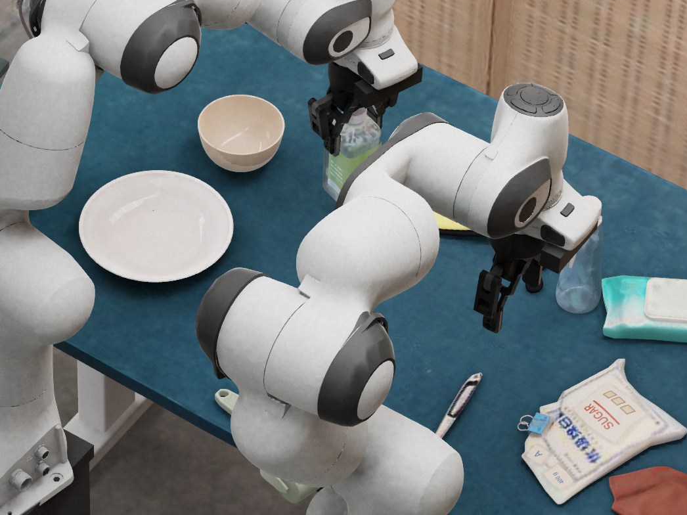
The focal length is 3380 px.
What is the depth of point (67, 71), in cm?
379.4
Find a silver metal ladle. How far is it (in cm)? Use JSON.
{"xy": [460, 401], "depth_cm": 428.6}
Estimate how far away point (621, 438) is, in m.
4.240
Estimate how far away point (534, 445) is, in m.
4.236
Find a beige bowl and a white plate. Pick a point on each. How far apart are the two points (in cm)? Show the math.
Beige bowl: at (238, 141), depth: about 461.8 cm
White plate: at (163, 221), depth: about 449.6 cm
Gap across the image: about 14.1 cm
Depth gap = 461.8 - 449.6 = 12.2 cm
Total distance = sqrt(gap across the image^2 + depth gap^2) = sqrt(14.1^2 + 12.2^2) = 18.6 cm
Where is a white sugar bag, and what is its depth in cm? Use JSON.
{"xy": [626, 411], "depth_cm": 426.0}
